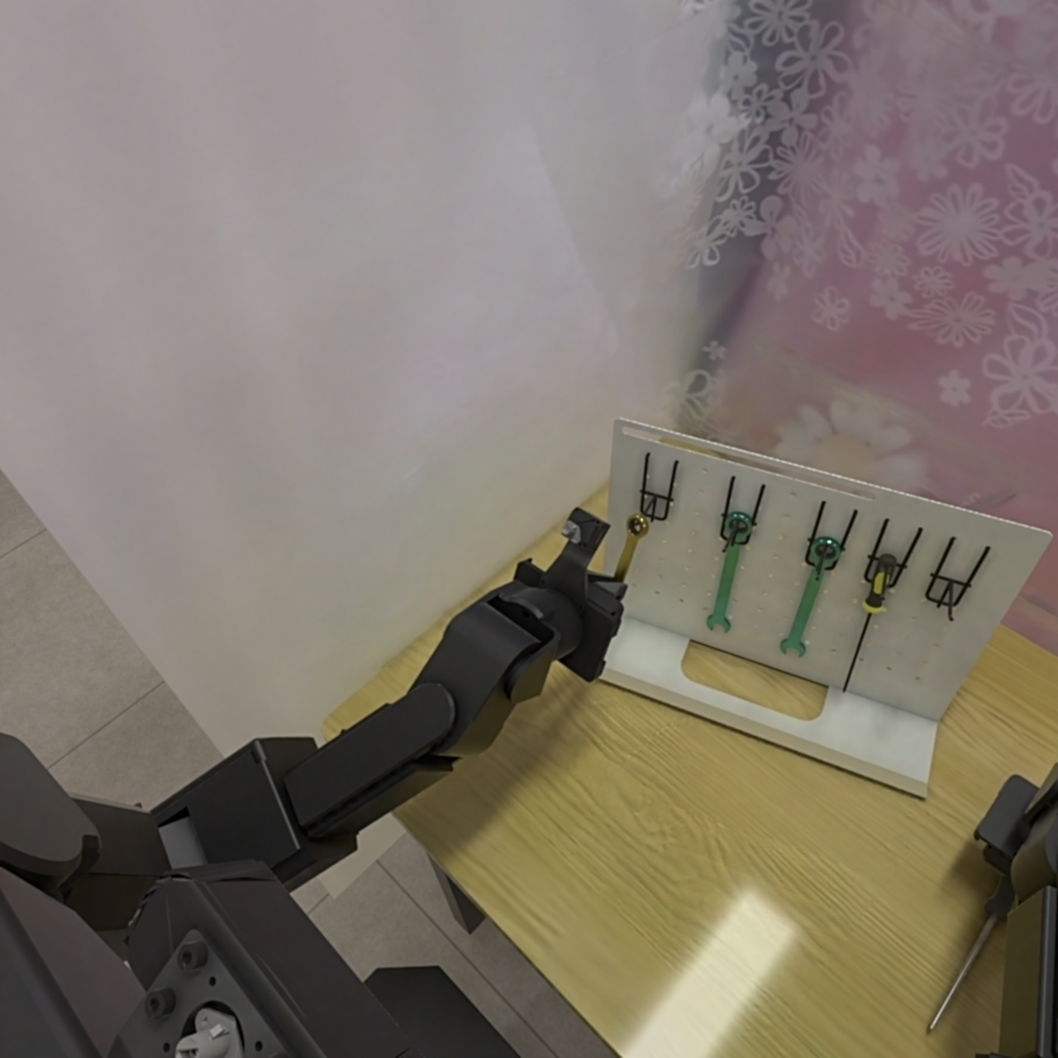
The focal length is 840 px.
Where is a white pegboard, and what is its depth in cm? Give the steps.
Pixel: (894, 726)
Opposite edges: (603, 562), (975, 661)
Apparent span = √((975 − 603)² + (661 − 562)²) = 385 px
True span ≈ 35.7 cm
Distance from the camera = focal length × true span ÷ apparent span = 840 × 35.7 ÷ 385 = 77.9 cm
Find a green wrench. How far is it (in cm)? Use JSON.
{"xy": [806, 605], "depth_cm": 79.2}
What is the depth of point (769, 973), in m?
0.699
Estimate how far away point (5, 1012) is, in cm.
25.9
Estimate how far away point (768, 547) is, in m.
0.771
